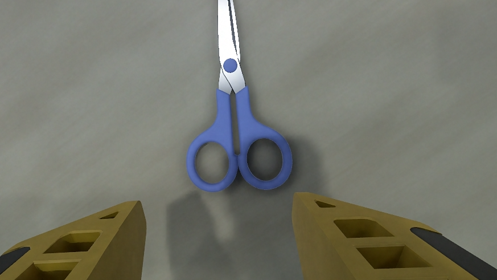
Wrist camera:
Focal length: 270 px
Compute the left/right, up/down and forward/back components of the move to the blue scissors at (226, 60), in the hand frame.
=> right 0.3 inches; up 1.0 inches; forward 3.6 inches
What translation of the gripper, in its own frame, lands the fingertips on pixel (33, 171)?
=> left 4.9 inches; down 1.9 inches; forward 3.0 inches
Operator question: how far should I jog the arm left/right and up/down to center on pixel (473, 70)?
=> right 5.8 inches; up 0.9 inches
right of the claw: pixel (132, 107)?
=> no
